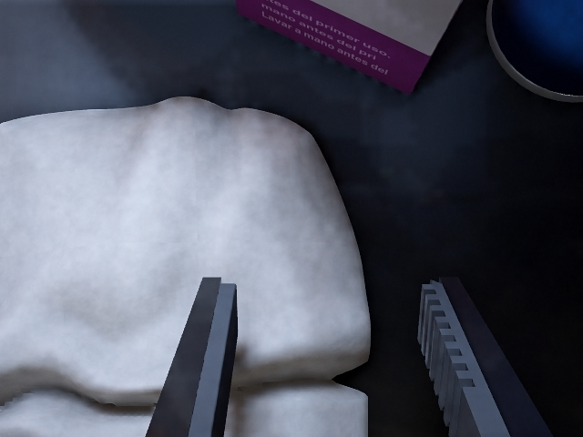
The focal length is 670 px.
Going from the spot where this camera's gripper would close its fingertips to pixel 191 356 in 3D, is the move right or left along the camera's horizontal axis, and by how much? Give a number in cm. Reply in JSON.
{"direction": "left", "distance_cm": 2.3}

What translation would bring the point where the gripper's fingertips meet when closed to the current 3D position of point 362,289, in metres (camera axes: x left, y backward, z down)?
(-0.009, -0.030, 0.000)

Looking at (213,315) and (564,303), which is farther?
(564,303)

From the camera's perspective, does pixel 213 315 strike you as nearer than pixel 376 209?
Yes

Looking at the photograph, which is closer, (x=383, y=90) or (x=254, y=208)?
(x=254, y=208)

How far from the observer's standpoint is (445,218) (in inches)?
6.69

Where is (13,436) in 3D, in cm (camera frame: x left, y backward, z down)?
(5.7, -13.6, 4.4)

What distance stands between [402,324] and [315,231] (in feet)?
0.11

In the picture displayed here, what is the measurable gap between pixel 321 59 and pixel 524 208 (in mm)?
65

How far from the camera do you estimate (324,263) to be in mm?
156

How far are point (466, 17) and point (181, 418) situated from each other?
5.35 inches

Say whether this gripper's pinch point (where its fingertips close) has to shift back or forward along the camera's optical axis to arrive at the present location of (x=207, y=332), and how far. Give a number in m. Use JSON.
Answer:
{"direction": "back", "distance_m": 0.020}

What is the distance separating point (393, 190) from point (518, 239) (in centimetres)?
3.4

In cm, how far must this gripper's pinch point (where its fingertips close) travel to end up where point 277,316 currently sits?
1.9

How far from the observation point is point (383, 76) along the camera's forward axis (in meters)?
0.17

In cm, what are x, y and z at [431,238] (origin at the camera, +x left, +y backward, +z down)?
(-3.5, -16.9, 0.5)

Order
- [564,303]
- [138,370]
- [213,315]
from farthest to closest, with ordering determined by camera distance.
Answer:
[564,303] → [138,370] → [213,315]

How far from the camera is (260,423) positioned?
0.469ft

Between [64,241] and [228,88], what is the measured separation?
0.194ft

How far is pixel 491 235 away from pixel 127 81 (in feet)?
0.34

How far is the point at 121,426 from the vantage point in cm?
13.9

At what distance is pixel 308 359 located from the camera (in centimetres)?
14.6

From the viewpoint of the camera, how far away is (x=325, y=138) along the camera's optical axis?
0.572 ft

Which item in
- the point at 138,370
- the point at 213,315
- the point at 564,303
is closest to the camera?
the point at 213,315

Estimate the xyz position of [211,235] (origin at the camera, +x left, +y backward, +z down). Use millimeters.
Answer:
(18, -149, 4)

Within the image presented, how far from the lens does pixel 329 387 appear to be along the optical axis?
158 mm

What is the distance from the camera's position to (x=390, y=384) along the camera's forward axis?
16.2 cm
